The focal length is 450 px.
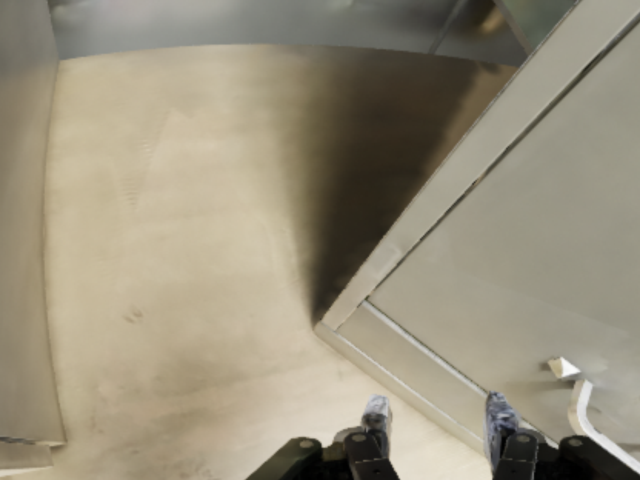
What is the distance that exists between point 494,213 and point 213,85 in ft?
1.462

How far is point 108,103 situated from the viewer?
48.6 cm

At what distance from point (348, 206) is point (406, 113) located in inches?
7.10

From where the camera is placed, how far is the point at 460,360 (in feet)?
0.948

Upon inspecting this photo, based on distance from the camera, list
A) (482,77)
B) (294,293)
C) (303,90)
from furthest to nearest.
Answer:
(482,77) → (303,90) → (294,293)

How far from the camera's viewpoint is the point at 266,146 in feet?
1.658

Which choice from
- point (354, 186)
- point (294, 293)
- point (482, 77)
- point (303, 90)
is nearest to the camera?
point (294, 293)

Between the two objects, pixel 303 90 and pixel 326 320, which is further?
pixel 303 90

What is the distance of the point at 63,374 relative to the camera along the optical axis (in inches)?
14.00

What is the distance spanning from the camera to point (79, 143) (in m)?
0.456

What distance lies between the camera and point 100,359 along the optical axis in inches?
14.57

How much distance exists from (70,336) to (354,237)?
309mm

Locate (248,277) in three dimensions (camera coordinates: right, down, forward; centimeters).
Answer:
(-7.1, 3.6, 43.5)

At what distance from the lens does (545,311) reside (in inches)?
7.84

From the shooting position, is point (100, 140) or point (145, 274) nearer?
point (145, 274)

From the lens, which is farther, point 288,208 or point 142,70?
point 142,70

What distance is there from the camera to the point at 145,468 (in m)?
0.337

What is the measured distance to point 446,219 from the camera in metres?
0.202

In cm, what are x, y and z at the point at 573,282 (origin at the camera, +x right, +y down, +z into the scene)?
(11.1, 1.8, 17.4)

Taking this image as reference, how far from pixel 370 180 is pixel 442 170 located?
337mm

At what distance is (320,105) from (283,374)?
33.0 centimetres

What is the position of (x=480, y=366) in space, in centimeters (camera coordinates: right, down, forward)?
(10.7, 8.6, 27.8)
